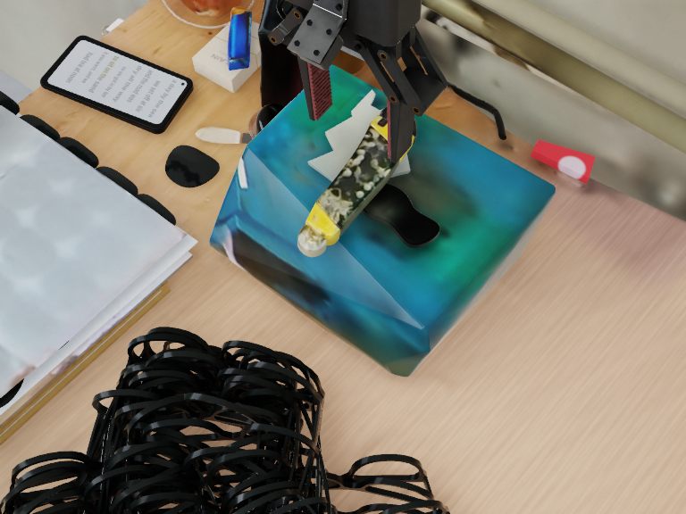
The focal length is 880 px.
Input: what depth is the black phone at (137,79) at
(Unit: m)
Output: 0.982
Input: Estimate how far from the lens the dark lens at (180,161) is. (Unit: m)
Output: 0.932
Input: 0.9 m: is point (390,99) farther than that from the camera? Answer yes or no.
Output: No.
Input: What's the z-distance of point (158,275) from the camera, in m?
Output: 0.806
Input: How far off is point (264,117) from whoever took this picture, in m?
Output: 0.922
